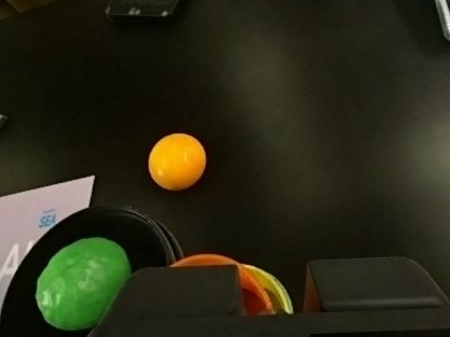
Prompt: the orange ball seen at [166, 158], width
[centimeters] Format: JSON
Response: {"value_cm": 7.3}

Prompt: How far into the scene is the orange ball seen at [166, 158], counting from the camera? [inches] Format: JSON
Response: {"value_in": 13.9}

